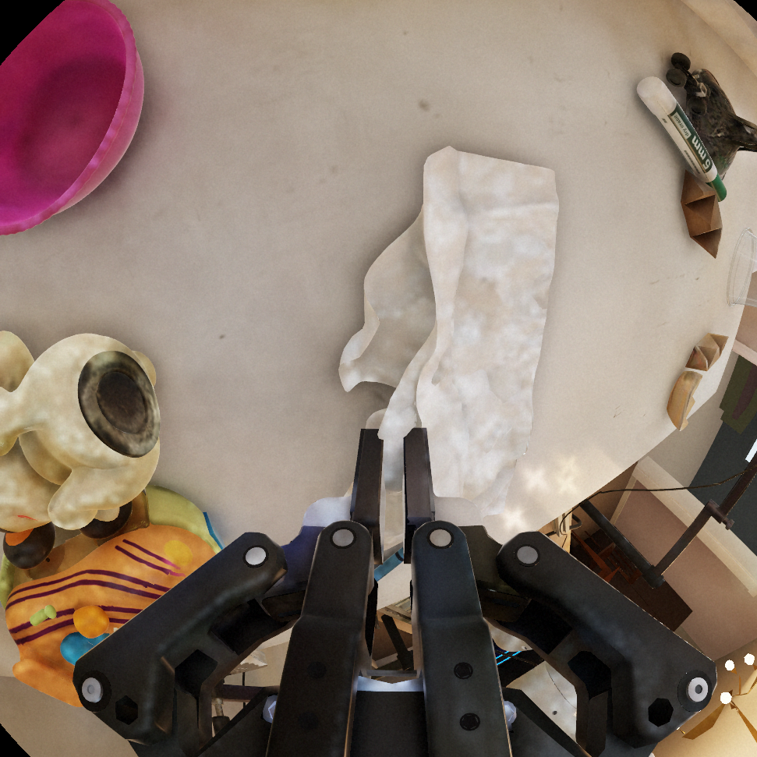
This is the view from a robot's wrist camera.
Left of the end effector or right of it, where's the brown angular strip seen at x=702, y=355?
right
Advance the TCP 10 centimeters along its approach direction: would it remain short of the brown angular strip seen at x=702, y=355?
yes
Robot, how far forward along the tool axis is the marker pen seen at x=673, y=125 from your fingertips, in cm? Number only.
8.6
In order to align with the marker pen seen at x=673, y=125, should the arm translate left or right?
right
